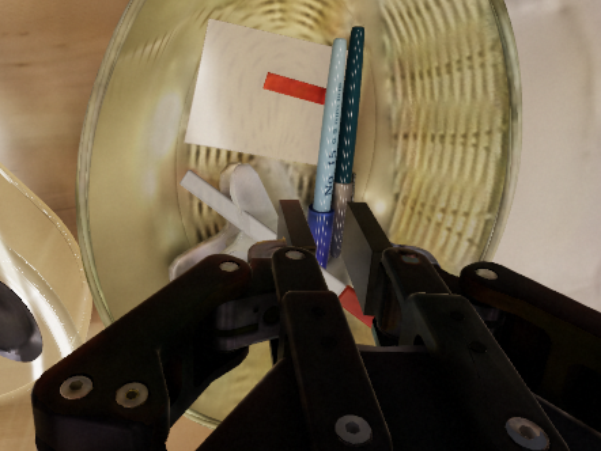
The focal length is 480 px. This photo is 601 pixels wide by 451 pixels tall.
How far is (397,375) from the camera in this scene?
3.78 inches

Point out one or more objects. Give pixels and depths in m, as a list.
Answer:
- dark metal utensil (22, 334): 0.247 m
- light blue pen (321, 222): 0.243 m
- flat beige square (279, 87): 0.216 m

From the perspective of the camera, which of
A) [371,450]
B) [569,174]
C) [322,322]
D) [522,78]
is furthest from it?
[569,174]

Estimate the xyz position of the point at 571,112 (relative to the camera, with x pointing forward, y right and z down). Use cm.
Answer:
(27.1, 14.3, -6.3)

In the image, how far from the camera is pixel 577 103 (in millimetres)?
269

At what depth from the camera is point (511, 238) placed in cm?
30.0

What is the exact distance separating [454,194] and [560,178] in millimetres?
104

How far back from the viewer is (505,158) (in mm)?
199

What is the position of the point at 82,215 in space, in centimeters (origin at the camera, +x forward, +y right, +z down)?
(16.2, -7.8, -0.4)

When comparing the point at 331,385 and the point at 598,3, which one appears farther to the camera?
the point at 598,3

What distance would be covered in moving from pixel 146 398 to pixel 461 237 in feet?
0.57

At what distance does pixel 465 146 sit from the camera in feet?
0.69

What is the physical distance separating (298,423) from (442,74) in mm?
164

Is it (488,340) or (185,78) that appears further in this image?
(185,78)

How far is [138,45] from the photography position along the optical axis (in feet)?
0.50

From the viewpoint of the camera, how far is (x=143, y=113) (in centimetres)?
18.5

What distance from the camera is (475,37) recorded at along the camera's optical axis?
18.3cm

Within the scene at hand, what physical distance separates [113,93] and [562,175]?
9.80 inches
